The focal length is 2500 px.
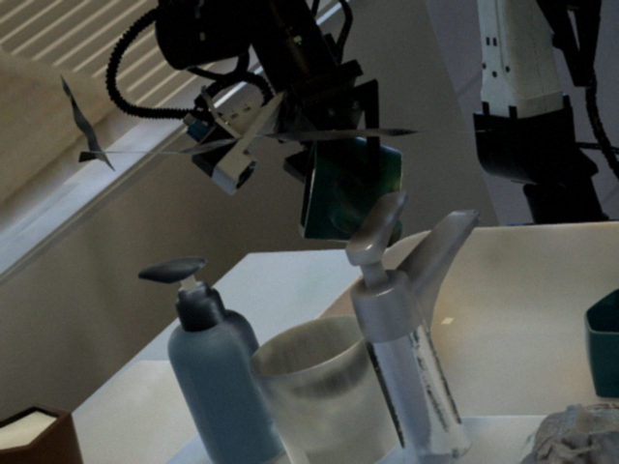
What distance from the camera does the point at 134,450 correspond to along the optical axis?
7.398 ft

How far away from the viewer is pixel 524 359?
6.871ft

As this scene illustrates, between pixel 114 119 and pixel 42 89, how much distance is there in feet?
0.377

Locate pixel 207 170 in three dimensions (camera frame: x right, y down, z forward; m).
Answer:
(-0.083, -0.050, 2.035)

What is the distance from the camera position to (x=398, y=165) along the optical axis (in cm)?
201.4

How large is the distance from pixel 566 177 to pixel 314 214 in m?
0.316

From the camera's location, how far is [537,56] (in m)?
2.212

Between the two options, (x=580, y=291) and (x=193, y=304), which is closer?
(x=193, y=304)

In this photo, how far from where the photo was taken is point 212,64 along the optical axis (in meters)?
2.844

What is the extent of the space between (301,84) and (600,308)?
0.303m

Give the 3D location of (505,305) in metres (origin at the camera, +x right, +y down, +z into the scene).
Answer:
(0.169, 0.064, 2.153)

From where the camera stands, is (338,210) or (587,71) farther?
(338,210)

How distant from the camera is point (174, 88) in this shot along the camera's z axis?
2790mm

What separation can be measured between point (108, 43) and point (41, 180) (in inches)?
7.37

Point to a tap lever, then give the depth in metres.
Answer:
(371,240), 1.736 metres

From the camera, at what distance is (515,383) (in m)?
2.065

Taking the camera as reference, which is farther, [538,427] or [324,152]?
[324,152]

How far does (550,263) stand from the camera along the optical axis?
211.5cm
